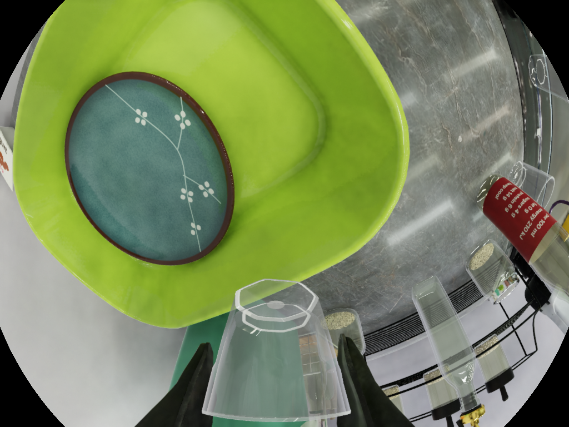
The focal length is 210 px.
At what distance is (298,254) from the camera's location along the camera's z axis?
156mm

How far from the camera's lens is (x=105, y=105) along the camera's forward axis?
0.124 metres

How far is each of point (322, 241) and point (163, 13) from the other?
231 millimetres

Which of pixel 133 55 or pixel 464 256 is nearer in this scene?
pixel 133 55

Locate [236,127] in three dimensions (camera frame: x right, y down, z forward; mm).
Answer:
(-40, -72, 164)

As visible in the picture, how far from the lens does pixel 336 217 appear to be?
0.148m

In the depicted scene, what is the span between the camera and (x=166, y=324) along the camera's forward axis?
0.213 m

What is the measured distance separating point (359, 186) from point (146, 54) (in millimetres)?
209

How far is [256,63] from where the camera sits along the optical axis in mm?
134

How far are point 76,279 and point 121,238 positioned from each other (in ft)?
0.664

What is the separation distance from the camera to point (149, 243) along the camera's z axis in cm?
21.7

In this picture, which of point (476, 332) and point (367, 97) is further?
point (476, 332)

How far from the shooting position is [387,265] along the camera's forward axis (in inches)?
10.63

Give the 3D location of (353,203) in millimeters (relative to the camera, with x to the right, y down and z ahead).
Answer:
(47, -7, 140)

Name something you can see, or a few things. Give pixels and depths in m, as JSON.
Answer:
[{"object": "teal plate", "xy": [150, 155], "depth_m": 0.166}, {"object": "clear glass bottle", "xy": [448, 324], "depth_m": 0.218}, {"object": "clear small cup", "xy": [267, 351], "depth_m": 0.067}, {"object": "glass jar", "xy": [494, 270], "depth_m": 0.214}, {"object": "black wire rack", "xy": [486, 337], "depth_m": 0.207}]

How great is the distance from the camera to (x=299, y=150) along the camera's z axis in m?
0.177

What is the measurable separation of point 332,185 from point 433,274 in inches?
11.55

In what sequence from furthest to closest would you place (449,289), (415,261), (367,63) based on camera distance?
(449,289) > (415,261) > (367,63)
